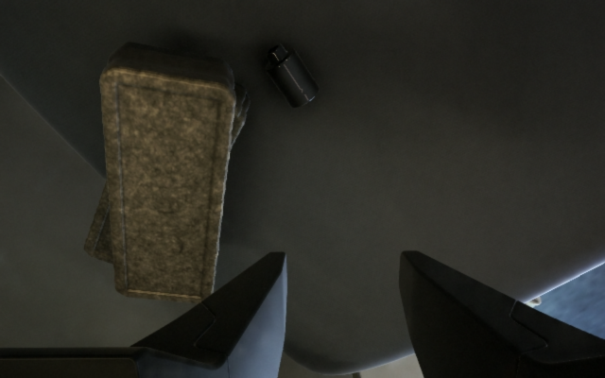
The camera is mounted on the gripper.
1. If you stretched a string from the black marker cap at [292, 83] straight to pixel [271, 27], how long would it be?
About 30 mm.
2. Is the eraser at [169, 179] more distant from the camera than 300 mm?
No.
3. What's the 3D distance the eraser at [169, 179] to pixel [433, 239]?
About 182 mm.
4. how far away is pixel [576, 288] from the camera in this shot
About 1482 mm.
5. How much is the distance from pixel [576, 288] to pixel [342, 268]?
About 1535 mm.
